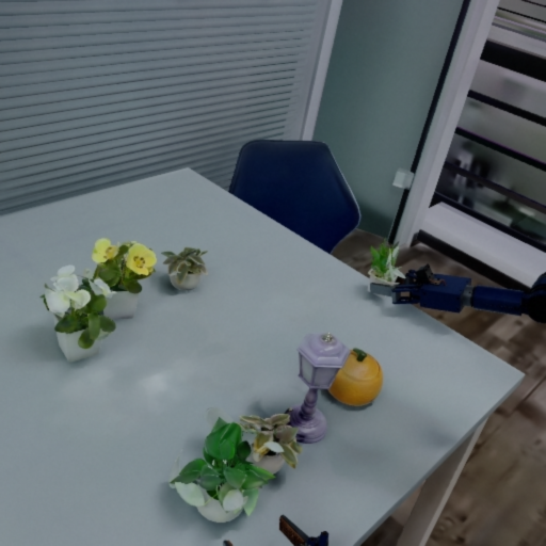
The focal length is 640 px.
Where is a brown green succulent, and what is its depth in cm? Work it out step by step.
Location: (189, 268)
Opposite edges: (183, 248), (191, 289)
Size in pixels = sqrt((191 - 183)^2 + (289 - 248)^2) = 42 px
Actual size ≈ 8.4 cm
Distance = focal length * actual size / size in pixels = 640 * 8.4 / 42 = 128.0 cm
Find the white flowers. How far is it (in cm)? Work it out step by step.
Location: (75, 326)
Opposite edges: (66, 265), (100, 349)
Size in pixels = sqrt((100 - 66)^2 + (349 - 265)^2) = 91 px
Actual size ≈ 15.3 cm
Distance = focal length * actual size / size in pixels = 640 * 15.3 / 91 = 107.6 cm
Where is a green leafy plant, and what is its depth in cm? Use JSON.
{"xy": [239, 479], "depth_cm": 82.9}
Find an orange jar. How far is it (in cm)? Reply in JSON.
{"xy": [352, 390], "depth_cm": 106.3}
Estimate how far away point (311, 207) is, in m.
1.977
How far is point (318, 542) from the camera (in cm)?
77.8
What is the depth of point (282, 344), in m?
1.198
